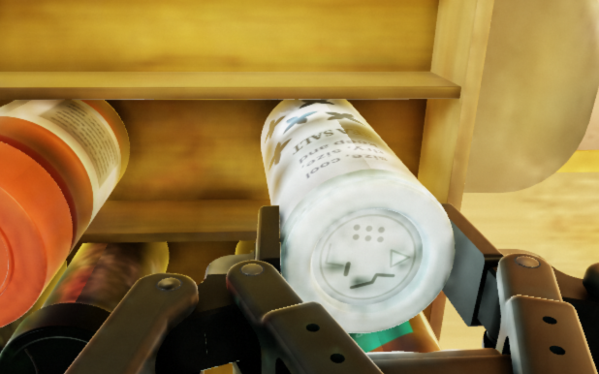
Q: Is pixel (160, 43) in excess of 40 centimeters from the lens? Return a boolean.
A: False
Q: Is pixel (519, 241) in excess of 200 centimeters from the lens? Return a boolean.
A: False
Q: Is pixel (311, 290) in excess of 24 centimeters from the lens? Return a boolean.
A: False
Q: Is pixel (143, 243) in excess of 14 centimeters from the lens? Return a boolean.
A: True
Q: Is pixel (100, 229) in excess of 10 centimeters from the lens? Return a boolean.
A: True
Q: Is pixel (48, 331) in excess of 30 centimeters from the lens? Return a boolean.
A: False
